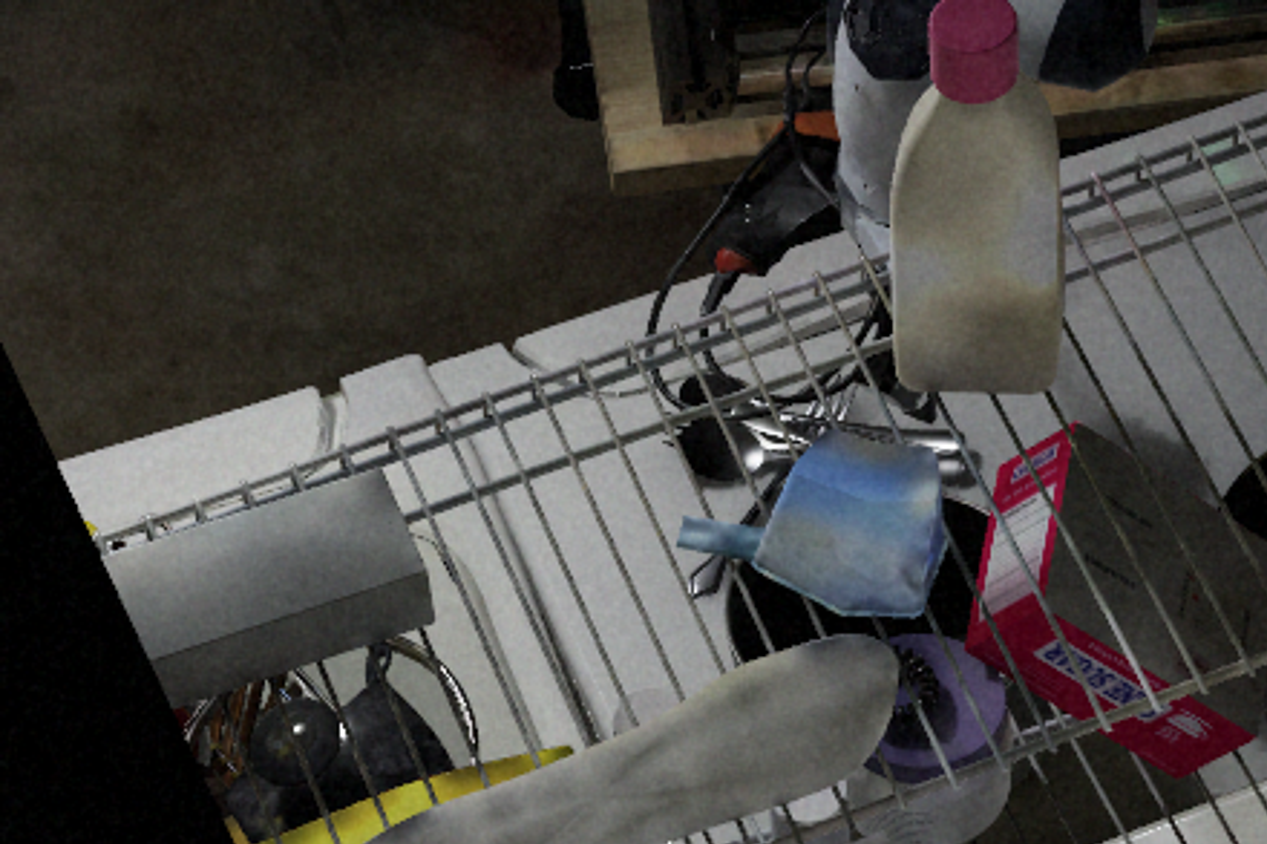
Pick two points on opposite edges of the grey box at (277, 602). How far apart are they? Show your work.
True size ≈ 7.8 cm
Edge pixels: (247, 510), (298, 667)
Apparent size = √((298 - 247)² + (667 - 510)²) = 165 px
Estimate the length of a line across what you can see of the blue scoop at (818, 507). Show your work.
True size ≈ 7.9 cm
Edge pixels: (802, 593), (834, 429)
Apparent size = √((834 - 802)² + (593 - 429)²) = 167 px
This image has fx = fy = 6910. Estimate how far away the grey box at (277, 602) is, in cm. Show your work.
Depth = focal length · true size / apparent size = 6910 · 7.8 / 165 = 326.7 cm
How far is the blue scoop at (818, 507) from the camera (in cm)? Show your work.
Depth = focal length · true size / apparent size = 6910 · 7.9 / 167 = 326.9 cm
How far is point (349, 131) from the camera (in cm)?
552.4
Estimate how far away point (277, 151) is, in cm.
551.4
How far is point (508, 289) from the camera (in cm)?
542.4
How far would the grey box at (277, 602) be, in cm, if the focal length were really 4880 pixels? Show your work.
Depth = focal length · true size / apparent size = 4880 · 7.8 / 165 = 230.7 cm
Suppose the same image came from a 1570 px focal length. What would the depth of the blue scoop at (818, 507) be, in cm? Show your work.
Depth = focal length · true size / apparent size = 1570 · 7.9 / 167 = 74.3 cm
